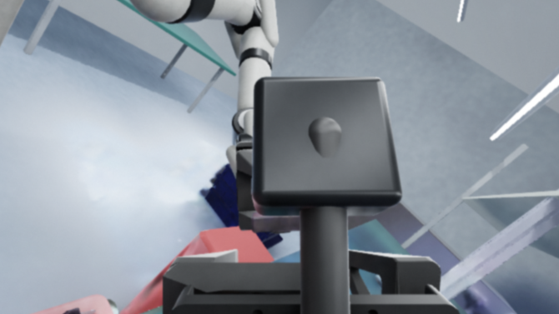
**Question:** Guess how far the spot at pixel (159, 2) is from the lens. I need it in cm.
**Answer:** 34.5

**Question:** Guess how far the spot at pixel (358, 86) is from the lens. I need it in cm.
**Answer:** 9.0

**Question:** Guess how far the metal post at (455, 284) is from the lens. I need it in cm.
**Answer:** 68.3

**Question:** Guess how far the spot at pixel (291, 114) is from the lens. I need it in cm.
**Answer:** 8.6

